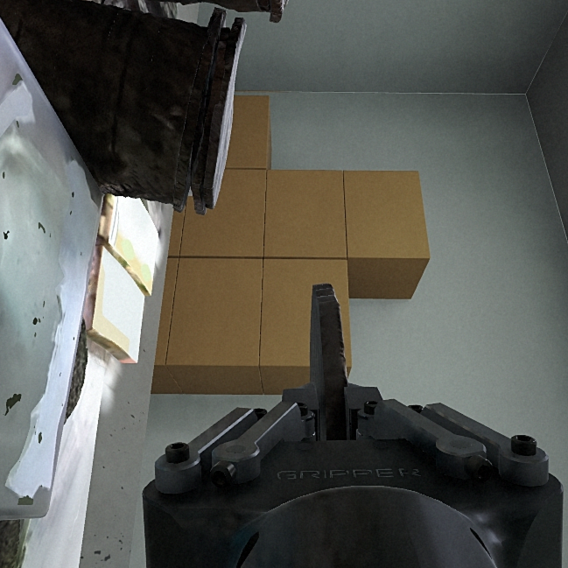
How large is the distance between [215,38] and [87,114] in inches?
5.64

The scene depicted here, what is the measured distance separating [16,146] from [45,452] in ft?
0.82

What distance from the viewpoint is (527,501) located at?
0.348 feet

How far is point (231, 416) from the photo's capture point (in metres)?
0.14

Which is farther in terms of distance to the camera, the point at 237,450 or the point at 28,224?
the point at 28,224

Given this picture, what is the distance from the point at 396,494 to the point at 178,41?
514 mm

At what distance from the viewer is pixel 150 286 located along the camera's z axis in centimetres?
129.5

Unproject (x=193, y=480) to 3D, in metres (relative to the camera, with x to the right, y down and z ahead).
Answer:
(-0.020, 0.043, 0.115)

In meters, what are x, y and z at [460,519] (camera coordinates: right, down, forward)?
(0.030, 0.041, 0.089)

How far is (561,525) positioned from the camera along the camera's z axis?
0.11 meters

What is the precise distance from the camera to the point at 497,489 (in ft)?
0.36

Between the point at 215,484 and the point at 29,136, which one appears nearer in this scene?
the point at 215,484

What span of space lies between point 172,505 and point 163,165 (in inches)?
18.16

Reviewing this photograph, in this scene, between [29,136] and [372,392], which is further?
[29,136]

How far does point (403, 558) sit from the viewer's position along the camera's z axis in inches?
2.73

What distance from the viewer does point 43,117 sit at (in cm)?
43.5

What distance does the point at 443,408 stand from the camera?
0.14 metres
